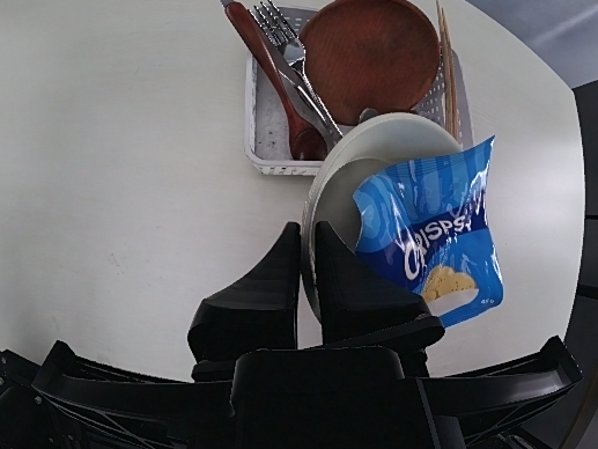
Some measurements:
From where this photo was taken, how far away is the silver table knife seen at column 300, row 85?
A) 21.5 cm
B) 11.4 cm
A)
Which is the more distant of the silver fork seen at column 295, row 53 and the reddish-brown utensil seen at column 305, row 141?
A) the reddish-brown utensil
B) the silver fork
A)
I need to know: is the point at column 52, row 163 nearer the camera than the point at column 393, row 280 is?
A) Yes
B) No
B)
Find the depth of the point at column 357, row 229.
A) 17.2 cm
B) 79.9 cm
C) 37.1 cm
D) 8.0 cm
A)
